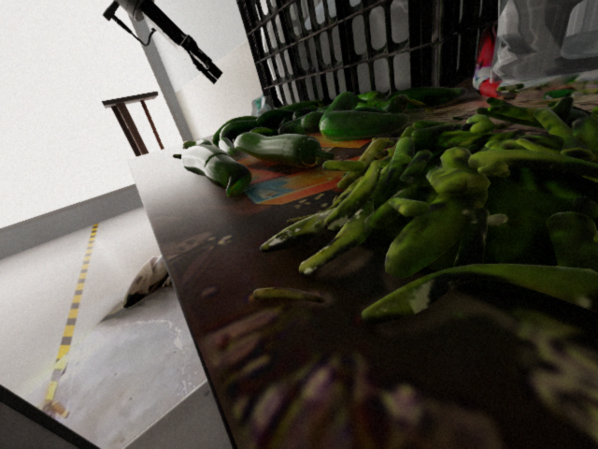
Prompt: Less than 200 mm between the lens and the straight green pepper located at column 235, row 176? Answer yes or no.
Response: Yes.

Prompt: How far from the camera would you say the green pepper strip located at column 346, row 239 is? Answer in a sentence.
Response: From the lens, the green pepper strip located at column 346, row 239 is about 74 mm away.

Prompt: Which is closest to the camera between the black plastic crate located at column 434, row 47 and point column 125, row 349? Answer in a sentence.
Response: Comparing the black plastic crate located at column 434, row 47 and point column 125, row 349, the smaller distance from the camera belongs to the black plastic crate located at column 434, row 47.

